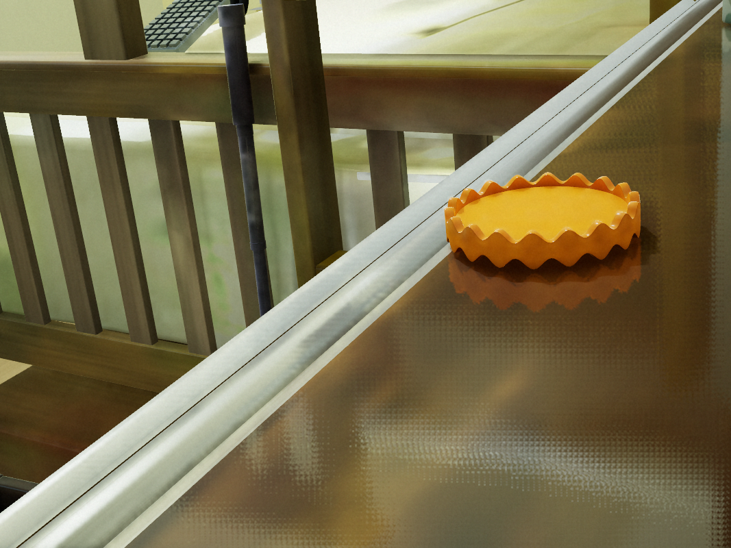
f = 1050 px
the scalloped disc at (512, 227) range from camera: 6.7 inches
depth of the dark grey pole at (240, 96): 44.0 inches
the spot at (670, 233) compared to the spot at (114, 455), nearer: The spot at (114, 455)
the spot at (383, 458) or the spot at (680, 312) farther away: The spot at (680, 312)
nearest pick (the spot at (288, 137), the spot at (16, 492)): The spot at (16, 492)
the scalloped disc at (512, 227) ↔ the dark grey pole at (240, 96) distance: 38.5 inches
